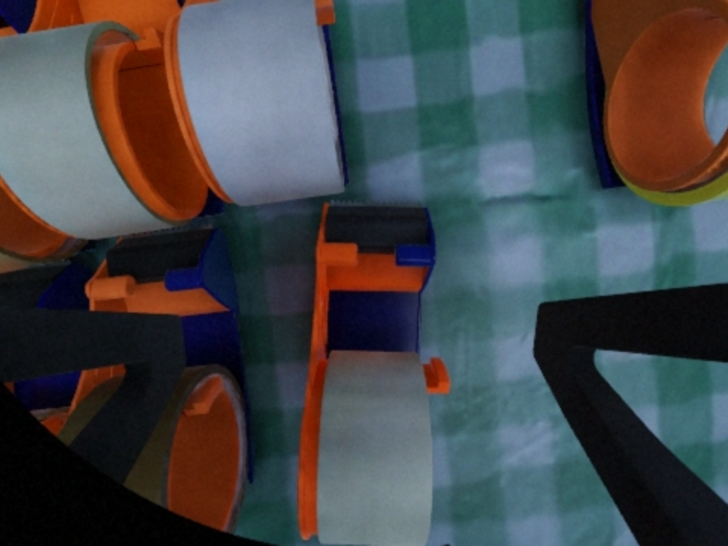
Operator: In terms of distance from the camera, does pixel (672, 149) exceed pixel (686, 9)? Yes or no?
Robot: Yes.
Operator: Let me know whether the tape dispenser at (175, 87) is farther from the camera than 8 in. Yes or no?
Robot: No.
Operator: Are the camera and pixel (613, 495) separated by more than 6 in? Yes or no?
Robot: No.
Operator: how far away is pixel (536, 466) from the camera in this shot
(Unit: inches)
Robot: Approximately 8.7 in.
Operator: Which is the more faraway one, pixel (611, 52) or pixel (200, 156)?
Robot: Pixel (611, 52).
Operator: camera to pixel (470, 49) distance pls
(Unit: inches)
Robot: Approximately 8.1 in.
